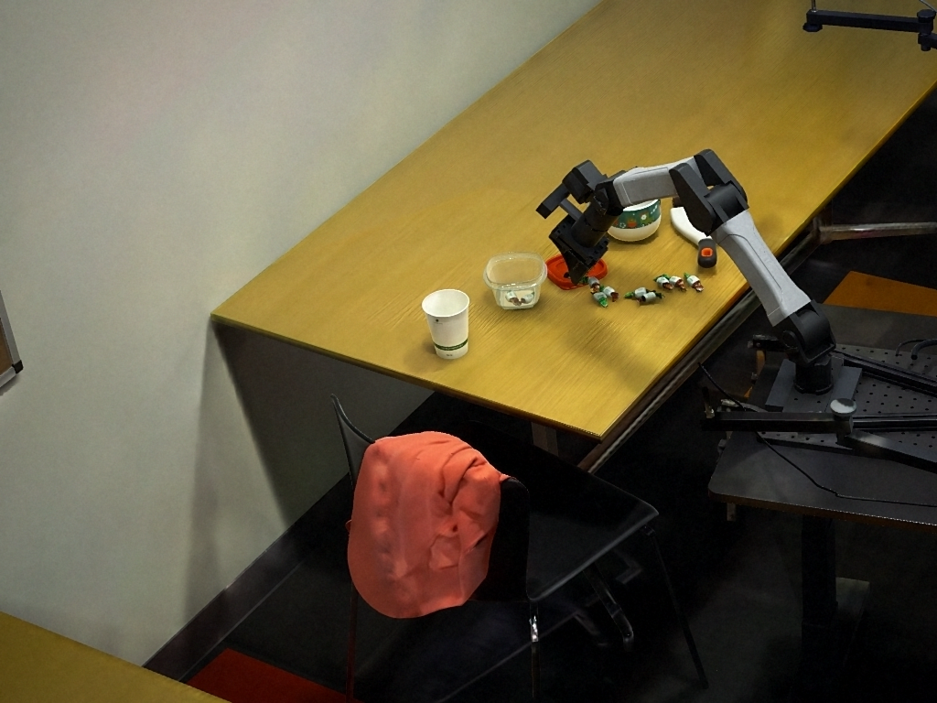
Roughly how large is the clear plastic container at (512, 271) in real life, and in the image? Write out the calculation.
Physical size ≈ 11.6 cm
Edge pixels: (484, 280), (544, 280)
Size in pixels = 544 − 484 = 60 px
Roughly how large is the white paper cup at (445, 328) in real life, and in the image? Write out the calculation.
Physical size ≈ 13.0 cm
Edge pixels: (445, 289), (445, 358)
Size in pixels = 358 − 289 = 69 px
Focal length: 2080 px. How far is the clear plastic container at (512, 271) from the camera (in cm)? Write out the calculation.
Distance from the camera = focal length × physical size ÷ size in pixels = 2080 × 11.6 ÷ 60 = 402.1 cm
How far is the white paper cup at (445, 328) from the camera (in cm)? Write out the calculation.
Distance from the camera = focal length × physical size ÷ size in pixels = 2080 × 13.0 ÷ 69 = 391.9 cm
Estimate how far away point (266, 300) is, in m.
4.134
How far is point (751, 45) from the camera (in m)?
4.824
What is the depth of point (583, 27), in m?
4.990
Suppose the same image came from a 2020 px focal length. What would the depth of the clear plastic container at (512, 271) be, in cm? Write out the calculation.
Distance from the camera = focal length × physical size ÷ size in pixels = 2020 × 11.6 ÷ 60 = 390.5 cm
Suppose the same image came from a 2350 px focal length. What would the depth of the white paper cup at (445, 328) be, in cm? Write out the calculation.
Distance from the camera = focal length × physical size ÷ size in pixels = 2350 × 13.0 ÷ 69 = 442.8 cm
